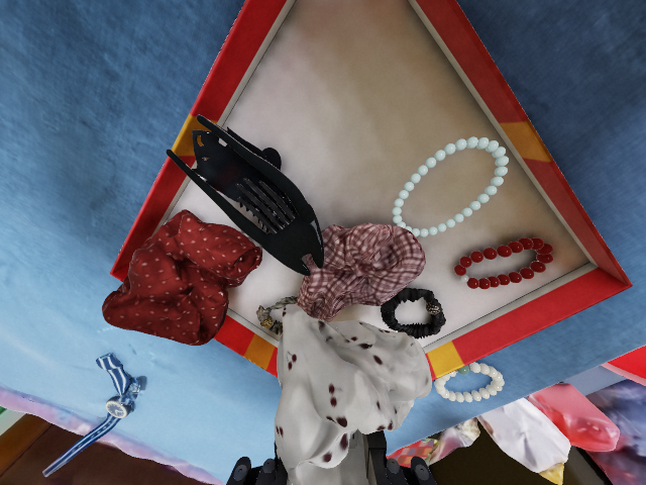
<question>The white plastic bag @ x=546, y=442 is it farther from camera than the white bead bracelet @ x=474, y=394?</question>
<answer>Yep.</answer>
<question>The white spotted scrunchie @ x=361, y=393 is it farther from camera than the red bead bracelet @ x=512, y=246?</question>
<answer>Nope.</answer>
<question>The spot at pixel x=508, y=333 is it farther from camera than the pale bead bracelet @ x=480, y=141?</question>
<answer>Yep.</answer>
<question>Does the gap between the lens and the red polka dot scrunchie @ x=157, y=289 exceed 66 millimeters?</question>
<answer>Yep.</answer>
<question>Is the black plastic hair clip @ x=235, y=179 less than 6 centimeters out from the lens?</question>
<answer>Nope.</answer>
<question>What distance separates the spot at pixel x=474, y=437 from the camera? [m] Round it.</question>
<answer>The camera is 0.70 meters from the spot at pixel x=474, y=437.</answer>
